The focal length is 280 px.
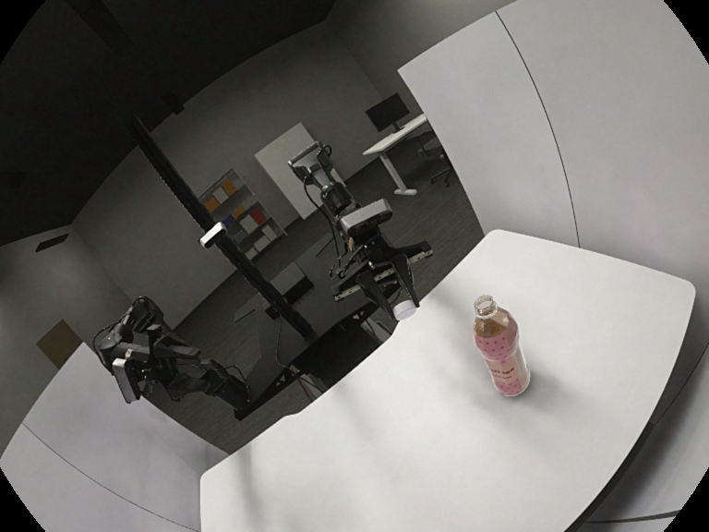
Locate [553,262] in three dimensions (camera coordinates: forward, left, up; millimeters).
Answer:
(534, -457, 7)

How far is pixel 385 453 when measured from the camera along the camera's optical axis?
0.441 metres

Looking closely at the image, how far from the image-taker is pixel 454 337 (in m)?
0.569

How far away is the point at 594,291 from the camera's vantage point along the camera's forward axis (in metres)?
0.411

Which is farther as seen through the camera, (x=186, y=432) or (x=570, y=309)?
(x=186, y=432)

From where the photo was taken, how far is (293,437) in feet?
1.940

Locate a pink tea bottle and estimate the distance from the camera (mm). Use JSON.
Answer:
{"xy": [487, 332], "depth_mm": 318}

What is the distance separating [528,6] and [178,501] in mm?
1340

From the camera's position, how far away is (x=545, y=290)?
500 mm

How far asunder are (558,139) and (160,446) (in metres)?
1.302

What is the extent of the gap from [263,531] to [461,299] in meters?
0.715

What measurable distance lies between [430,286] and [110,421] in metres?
1.907

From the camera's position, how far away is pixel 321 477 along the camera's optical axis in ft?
1.506

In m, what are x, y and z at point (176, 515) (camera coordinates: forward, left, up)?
(0.427, 0.476, -0.669)

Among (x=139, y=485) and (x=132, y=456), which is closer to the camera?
(x=139, y=485)

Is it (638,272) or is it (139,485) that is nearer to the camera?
(638,272)

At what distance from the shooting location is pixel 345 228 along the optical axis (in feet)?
1.249

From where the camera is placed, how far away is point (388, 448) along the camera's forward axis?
448 millimetres
